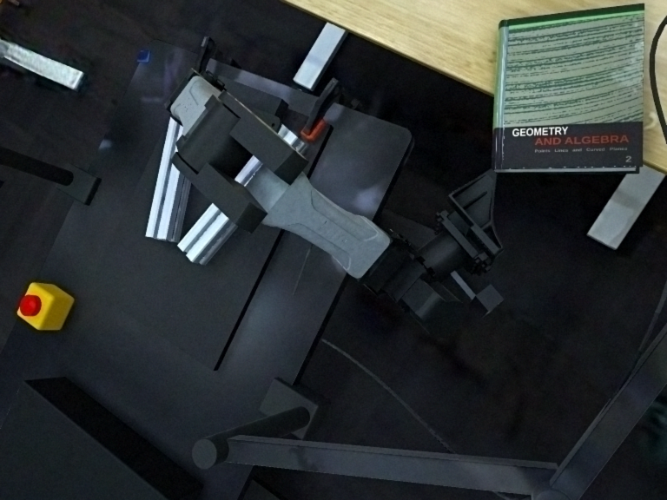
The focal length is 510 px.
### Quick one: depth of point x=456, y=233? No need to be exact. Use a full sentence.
Point x=456, y=233 lies at roughly 68 centimeters from the camera.

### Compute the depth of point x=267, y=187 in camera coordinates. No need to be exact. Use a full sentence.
Relative to the camera, point x=267, y=187 sits at a depth of 51 centimeters.

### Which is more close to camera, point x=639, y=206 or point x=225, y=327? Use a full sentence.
Looking at point x=639, y=206 and point x=225, y=327, the camera sits closer to point x=225, y=327.

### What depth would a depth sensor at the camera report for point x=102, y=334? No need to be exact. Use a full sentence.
Point x=102, y=334 appears at a camera distance of 95 centimeters.

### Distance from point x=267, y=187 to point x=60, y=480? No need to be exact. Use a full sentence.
The distance of point x=60, y=480 from point x=267, y=187 is about 66 centimeters.

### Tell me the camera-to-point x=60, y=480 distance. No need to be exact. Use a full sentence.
From the lens, point x=60, y=480 is about 82 centimeters away.

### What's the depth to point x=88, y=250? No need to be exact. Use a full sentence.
The camera sees point x=88, y=250 at a depth of 99 centimeters.

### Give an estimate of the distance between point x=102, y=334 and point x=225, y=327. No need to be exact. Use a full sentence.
The Euclidean distance from point x=102, y=334 to point x=225, y=327 measures 28 centimeters.

